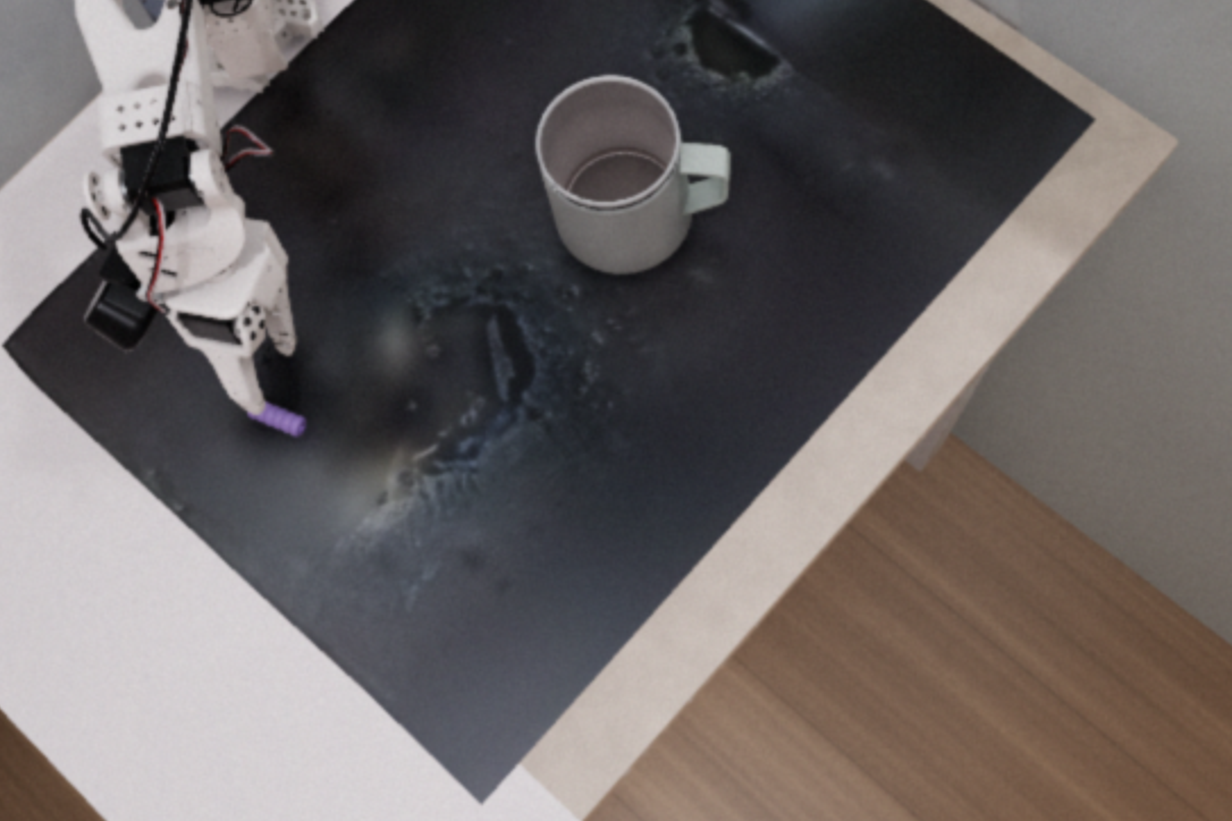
1. Can you tell whether the light grey cup located at 604,139 is broader than 6 cm? Reply YES or NO.
YES
